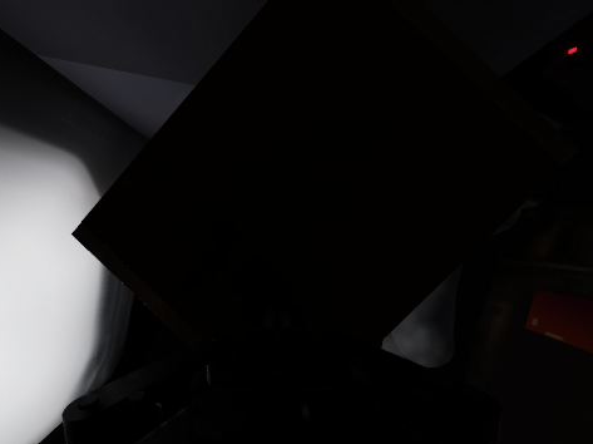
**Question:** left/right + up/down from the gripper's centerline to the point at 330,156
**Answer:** Right by 0.034 metres, then up by 0.106 metres

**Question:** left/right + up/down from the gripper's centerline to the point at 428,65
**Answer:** Right by 0.093 metres, then up by 0.160 metres

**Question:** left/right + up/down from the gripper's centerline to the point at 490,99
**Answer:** Right by 0.130 metres, then up by 0.139 metres

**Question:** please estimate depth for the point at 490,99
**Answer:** 0.144 metres

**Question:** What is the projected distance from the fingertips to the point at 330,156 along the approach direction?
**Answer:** 0.014 metres

